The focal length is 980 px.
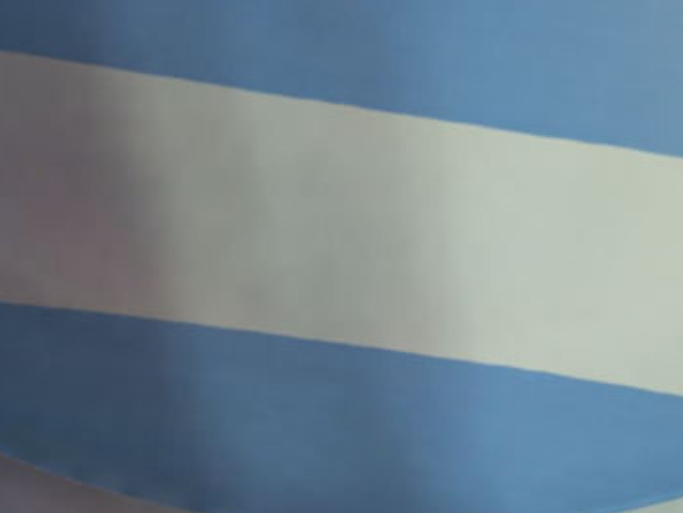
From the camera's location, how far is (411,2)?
0.10 meters

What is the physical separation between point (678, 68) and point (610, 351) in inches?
1.34

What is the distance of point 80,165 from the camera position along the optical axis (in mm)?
114

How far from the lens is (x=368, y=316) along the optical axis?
118 millimetres

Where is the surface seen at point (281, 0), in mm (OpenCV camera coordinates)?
(-6, -26, 104)

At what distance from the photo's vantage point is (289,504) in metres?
0.12

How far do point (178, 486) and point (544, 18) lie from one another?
0.07 meters

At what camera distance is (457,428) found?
12.0 centimetres

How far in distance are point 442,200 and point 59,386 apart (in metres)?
0.05

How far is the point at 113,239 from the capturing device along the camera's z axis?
0.12 m

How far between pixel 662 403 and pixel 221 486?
56 millimetres

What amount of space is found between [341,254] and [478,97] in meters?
0.02

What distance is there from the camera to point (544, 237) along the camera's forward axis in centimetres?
11.1

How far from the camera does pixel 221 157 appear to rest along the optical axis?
0.367 feet

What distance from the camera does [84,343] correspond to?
0.398 feet

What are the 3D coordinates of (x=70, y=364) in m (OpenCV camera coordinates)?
(-0.032, 0.013, 0.122)

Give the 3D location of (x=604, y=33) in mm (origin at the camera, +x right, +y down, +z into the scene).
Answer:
(27, -23, 101)
